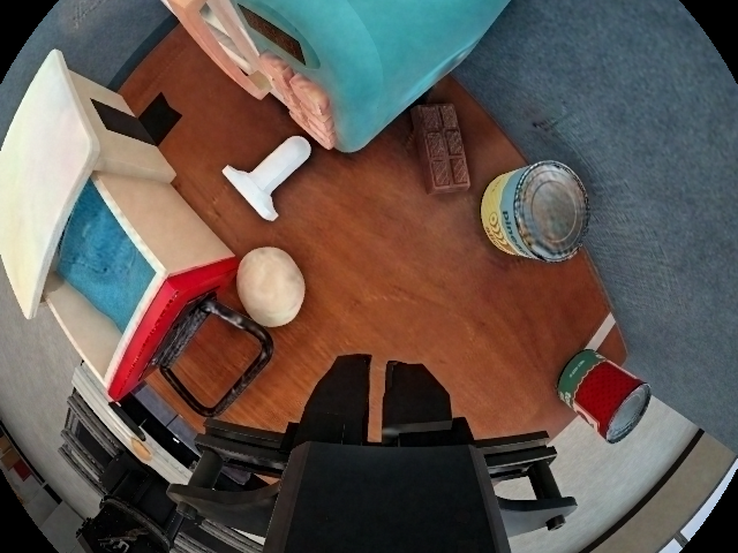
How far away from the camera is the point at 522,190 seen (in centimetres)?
14.6

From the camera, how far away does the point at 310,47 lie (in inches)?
2.38

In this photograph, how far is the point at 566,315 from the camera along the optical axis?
0.216 meters

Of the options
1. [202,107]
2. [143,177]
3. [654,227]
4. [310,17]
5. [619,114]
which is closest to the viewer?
[310,17]

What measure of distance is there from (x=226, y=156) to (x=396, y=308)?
17.1 centimetres

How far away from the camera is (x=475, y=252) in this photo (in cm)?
20.3

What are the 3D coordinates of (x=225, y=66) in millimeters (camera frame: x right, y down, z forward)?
(-71, -104, 102)

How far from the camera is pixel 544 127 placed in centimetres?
15.0

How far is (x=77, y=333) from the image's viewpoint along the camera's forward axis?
0.122 metres

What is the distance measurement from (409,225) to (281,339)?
0.127 meters

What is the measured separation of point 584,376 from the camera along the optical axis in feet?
0.646

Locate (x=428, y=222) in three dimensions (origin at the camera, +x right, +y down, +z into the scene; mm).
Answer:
(42, -38, 197)

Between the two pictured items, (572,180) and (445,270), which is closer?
(572,180)

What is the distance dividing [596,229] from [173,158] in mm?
345

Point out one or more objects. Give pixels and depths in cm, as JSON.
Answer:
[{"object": "white potato", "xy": [268, 294], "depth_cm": 16.7}, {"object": "chocolate bar", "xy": [435, 158], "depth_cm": 17.8}, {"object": "drawer cabinet", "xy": [75, 143], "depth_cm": 8.2}]

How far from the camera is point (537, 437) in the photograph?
0.205 ft

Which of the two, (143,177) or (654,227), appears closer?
(654,227)

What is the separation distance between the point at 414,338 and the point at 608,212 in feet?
0.578
